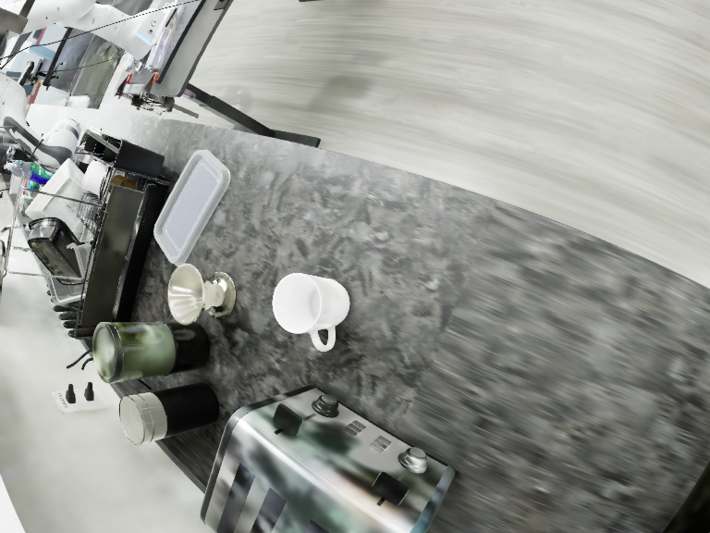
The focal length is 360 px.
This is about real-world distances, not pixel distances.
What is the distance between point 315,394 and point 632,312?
1.473 feet

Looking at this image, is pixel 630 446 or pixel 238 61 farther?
pixel 238 61

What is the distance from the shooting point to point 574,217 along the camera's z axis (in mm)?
1145

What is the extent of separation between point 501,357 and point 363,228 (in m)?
0.27

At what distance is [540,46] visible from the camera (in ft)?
4.00

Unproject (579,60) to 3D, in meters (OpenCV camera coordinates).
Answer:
(0.930, -0.854, 1.145)

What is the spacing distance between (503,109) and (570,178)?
0.39 meters

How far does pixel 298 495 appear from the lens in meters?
0.33

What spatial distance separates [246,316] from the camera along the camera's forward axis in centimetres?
61.9

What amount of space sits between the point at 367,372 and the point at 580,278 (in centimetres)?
31.9

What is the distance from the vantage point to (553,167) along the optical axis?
3.902 feet

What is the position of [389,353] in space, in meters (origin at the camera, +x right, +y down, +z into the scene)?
(0.049, 0.121, 0.500)

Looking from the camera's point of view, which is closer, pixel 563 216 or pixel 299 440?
pixel 299 440

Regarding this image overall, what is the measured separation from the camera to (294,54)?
179.2cm

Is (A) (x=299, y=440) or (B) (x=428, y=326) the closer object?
(A) (x=299, y=440)

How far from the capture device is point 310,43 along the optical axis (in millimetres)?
1753

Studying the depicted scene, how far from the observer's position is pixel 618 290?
1.222 ft
